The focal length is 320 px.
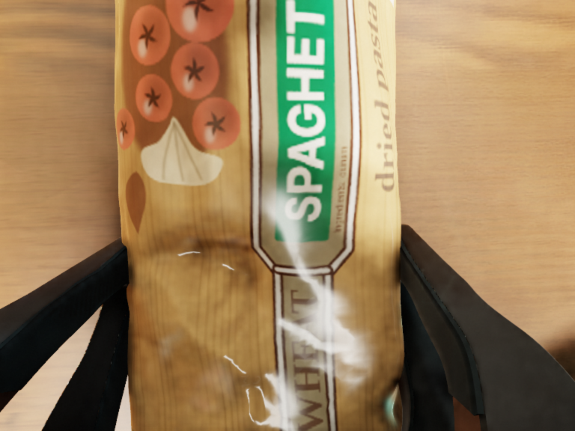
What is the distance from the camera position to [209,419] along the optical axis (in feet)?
0.268

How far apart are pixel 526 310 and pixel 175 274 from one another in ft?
0.486

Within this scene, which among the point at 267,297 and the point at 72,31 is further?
the point at 72,31

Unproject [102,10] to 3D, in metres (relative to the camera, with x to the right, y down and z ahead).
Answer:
(-0.074, -0.082, 0.128)

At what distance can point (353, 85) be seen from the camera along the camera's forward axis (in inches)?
2.82

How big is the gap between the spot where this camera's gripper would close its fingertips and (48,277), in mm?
93

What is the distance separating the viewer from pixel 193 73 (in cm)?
7.0

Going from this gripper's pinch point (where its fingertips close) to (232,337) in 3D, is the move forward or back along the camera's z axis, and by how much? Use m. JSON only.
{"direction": "back", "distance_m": 0.025}

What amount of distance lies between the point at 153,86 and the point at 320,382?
0.269 ft

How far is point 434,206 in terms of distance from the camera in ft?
0.450

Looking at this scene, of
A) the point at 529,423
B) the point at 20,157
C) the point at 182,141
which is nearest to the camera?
the point at 529,423

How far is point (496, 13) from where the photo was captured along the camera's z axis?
0.137 metres

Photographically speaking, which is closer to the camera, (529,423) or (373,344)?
(529,423)

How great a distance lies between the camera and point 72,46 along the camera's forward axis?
0.419 ft

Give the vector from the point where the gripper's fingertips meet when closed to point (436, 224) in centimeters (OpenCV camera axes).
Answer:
(7.2, -0.5, 3.4)

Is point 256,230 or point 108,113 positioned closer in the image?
point 256,230

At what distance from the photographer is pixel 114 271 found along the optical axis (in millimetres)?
84

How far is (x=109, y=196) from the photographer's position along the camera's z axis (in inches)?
5.09

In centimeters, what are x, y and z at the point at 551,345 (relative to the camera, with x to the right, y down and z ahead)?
(11.6, 5.7, 14.1)

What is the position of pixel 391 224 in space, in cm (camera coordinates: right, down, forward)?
(2.6, 0.2, 7.9)

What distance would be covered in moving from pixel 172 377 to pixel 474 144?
14.3 centimetres

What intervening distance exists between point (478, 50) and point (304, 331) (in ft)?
0.455

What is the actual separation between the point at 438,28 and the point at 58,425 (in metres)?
0.187

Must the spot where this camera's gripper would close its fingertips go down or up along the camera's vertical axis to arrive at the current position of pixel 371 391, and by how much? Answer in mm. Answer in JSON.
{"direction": "down", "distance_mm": 37}

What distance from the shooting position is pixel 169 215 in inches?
3.08

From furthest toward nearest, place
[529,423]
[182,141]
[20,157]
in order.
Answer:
[20,157]
[182,141]
[529,423]

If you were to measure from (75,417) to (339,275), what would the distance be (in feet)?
0.245
